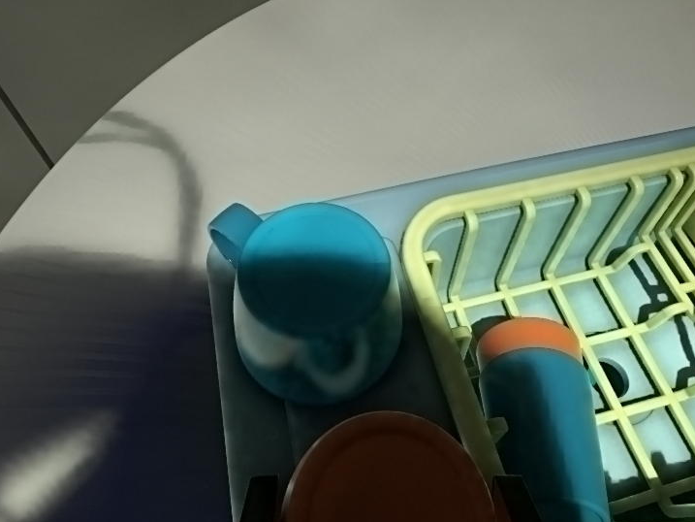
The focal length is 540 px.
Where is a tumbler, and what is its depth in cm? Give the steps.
Pixel: (508, 333)
Edges: (477, 347), (577, 338)
Size in the image = √((577 - 477)² + (347 - 338)²) = 100 px
True size ≈ 3.9 cm
Distance from the camera = focal length · true size / size in the image = 540 · 3.9 / 100 = 21.1 cm
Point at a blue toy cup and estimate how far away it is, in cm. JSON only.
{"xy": [332, 315], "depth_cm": 15.0}
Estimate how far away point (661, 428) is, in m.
0.232
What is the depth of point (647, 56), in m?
0.429
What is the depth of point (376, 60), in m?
0.421
